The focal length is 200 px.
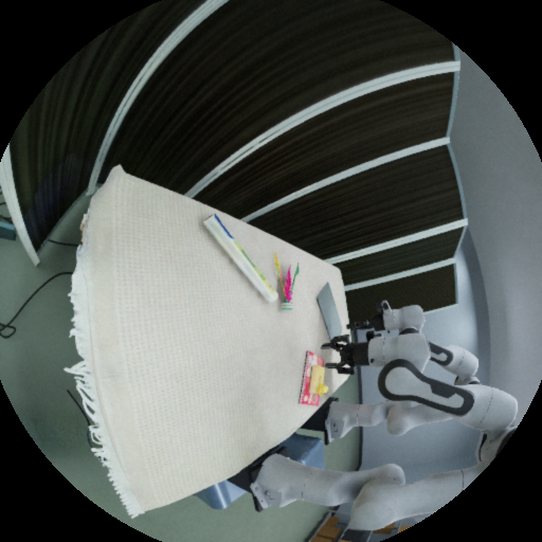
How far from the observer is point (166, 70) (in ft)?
1.11

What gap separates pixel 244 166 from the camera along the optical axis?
901 millimetres

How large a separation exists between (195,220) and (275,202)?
982 mm

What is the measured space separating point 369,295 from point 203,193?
175.2 centimetres

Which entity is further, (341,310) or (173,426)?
(341,310)

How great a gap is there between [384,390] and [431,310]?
6.075 ft

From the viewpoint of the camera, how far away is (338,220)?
50.42 inches

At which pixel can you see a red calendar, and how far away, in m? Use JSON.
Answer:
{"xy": [315, 397], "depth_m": 0.684}

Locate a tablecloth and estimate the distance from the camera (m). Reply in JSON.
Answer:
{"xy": [176, 398], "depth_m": 0.304}

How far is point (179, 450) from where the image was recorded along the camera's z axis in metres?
0.26

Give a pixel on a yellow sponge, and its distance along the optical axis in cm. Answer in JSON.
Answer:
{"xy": [314, 379], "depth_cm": 66.7}

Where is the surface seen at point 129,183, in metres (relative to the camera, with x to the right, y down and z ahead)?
(-0.298, -0.184, 0.323)

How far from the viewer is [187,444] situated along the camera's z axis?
277 millimetres

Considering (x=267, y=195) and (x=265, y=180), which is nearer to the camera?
(x=265, y=180)

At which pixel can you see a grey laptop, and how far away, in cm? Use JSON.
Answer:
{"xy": [333, 328], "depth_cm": 97.4}

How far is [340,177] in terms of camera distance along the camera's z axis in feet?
3.61

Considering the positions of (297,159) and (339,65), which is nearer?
(339,65)

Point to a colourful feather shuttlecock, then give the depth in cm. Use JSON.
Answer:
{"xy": [287, 299], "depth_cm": 65.4}

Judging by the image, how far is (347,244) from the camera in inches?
53.08

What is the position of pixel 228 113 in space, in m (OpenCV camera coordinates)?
(-0.159, -0.584, 0.576)

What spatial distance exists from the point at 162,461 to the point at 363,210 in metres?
1.46

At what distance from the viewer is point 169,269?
376mm
